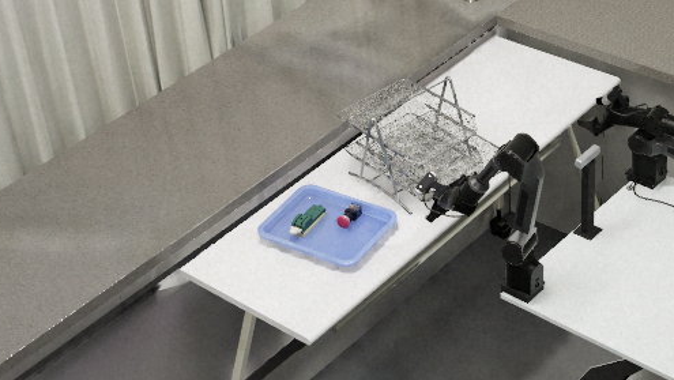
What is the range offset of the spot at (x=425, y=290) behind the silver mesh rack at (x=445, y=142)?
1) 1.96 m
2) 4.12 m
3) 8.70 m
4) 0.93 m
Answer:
4
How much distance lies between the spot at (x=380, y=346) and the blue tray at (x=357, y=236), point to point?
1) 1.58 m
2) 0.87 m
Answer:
2
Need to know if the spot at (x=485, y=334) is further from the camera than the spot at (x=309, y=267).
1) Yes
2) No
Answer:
1
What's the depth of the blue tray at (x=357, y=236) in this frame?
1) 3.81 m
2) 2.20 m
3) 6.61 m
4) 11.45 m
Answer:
1
